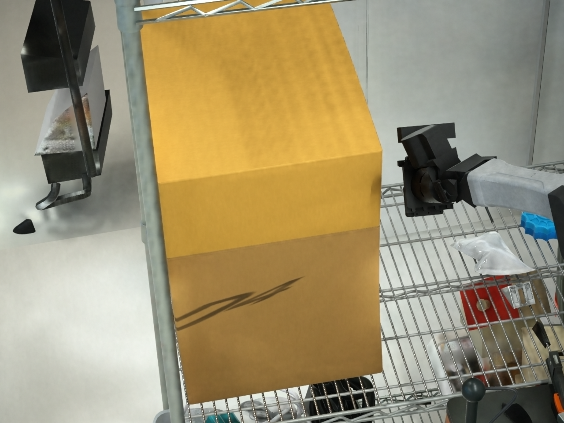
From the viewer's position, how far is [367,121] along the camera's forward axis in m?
2.024

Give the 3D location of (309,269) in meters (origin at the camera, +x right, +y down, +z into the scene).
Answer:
(0.041, 0.086, 2.102)

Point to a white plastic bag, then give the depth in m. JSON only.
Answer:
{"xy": [489, 260], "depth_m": 2.427}

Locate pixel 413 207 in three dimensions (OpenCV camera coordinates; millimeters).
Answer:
(215, -6, 2298)

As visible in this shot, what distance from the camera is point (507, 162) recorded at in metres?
3.503

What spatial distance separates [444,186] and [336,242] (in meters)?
0.201

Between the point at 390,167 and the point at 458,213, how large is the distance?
26.4 cm

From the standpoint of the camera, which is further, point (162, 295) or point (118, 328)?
point (118, 328)

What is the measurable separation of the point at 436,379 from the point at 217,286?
433 millimetres

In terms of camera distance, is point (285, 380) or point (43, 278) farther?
point (43, 278)

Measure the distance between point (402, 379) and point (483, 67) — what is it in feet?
2.469

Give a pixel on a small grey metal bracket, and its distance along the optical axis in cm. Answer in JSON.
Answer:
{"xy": [513, 292], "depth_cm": 239.6}

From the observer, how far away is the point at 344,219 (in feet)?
6.722

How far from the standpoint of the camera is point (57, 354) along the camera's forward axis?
10.854 feet

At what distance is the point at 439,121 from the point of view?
11.056 feet

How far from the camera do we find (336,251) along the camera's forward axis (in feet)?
6.851

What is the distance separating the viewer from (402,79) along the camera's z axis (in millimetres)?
3265

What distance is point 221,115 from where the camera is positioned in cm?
205.0

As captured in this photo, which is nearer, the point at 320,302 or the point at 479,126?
the point at 320,302
